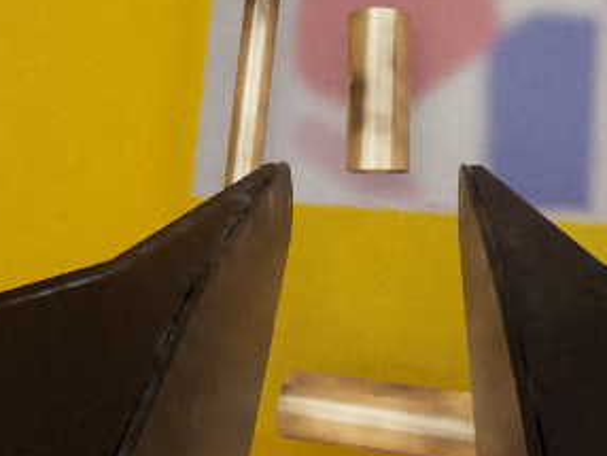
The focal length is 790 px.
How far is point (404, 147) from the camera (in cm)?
10.1
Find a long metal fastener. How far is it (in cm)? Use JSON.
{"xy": [259, 30], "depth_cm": 10.8}
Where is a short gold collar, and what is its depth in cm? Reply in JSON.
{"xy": [376, 119], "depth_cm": 10.0}
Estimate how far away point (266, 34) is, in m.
0.109
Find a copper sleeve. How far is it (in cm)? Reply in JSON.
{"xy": [323, 412], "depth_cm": 9.6}
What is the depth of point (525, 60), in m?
0.106
